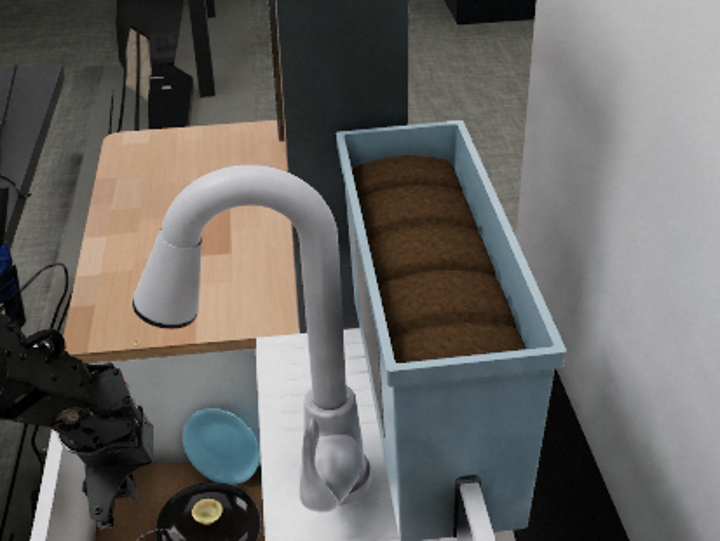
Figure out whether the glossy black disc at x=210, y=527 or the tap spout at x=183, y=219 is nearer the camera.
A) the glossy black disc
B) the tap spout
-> B) the tap spout
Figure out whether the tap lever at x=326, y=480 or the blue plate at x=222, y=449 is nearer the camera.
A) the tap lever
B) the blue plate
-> A) the tap lever
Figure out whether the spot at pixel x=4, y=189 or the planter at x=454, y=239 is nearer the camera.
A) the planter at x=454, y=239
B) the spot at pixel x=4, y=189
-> A) the planter at x=454, y=239
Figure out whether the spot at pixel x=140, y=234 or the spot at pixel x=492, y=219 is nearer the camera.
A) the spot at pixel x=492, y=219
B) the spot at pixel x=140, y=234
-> A) the spot at pixel x=492, y=219
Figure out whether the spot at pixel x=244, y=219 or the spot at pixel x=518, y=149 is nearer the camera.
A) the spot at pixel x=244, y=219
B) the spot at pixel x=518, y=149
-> A) the spot at pixel x=244, y=219
